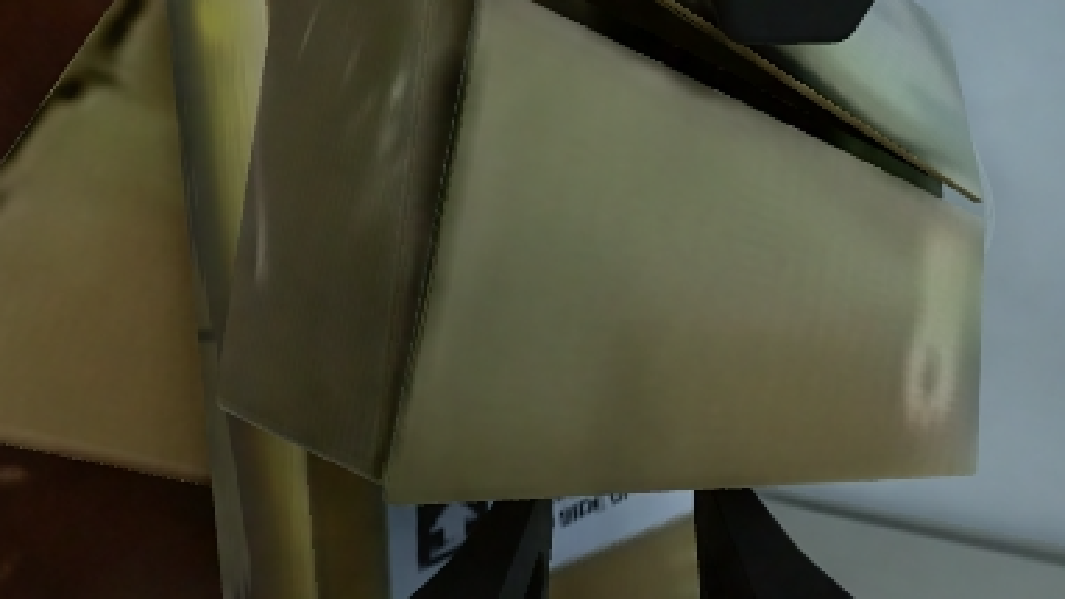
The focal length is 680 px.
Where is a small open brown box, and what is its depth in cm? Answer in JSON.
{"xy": [506, 179], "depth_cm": 6.2}
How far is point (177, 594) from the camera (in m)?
0.19
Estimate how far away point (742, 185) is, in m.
0.08
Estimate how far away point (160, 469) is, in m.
0.16
